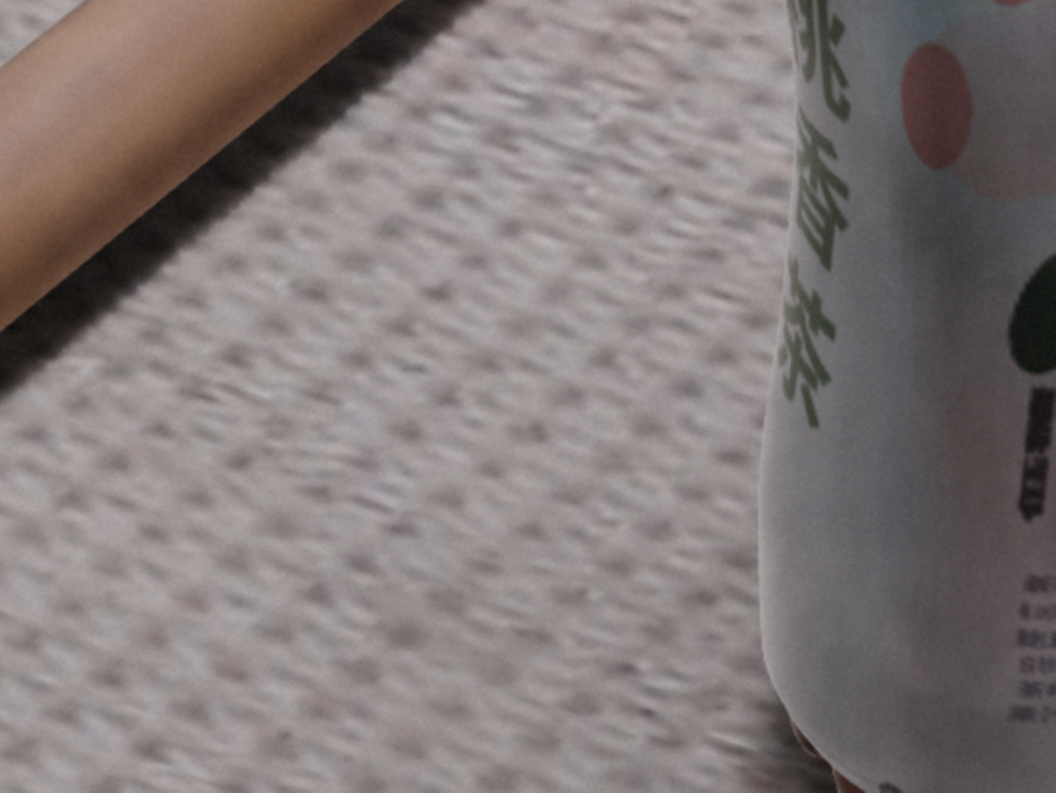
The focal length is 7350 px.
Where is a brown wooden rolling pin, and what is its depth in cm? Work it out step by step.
Position in the image: (113, 123)
Edge pixels: (53, 23), (181, 183)
Span in pixels = sqrt((181 - 53)^2 + (183 - 23)^2) = 205 px
True span: about 2.4 cm
Depth = focal length * true span / span in pixels = 7350 * 2.4 / 205 = 86.0 cm
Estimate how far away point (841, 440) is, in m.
0.754
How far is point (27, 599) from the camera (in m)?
0.824
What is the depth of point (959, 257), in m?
0.731
